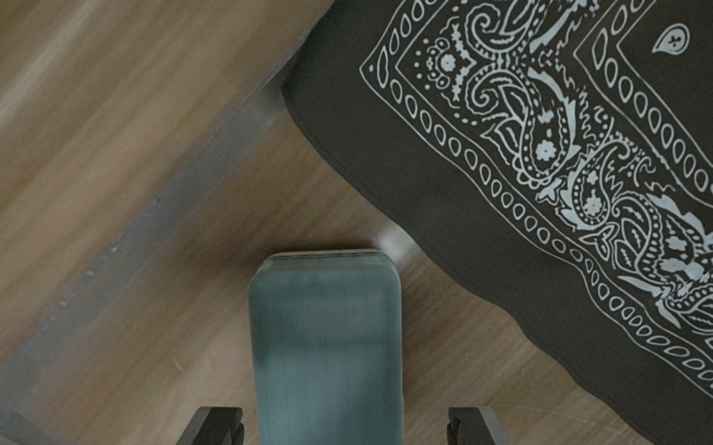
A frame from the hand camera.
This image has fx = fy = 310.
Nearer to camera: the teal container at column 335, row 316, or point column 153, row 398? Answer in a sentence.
Of the two, the teal container at column 335, row 316 and point column 153, row 398, the one nearest the camera is the teal container at column 335, row 316.
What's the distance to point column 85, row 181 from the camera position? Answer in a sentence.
The camera is separated from point column 85, row 181 by 0.175m.
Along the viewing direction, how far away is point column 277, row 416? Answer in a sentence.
The camera sees point column 277, row 416 at a depth of 0.146m.
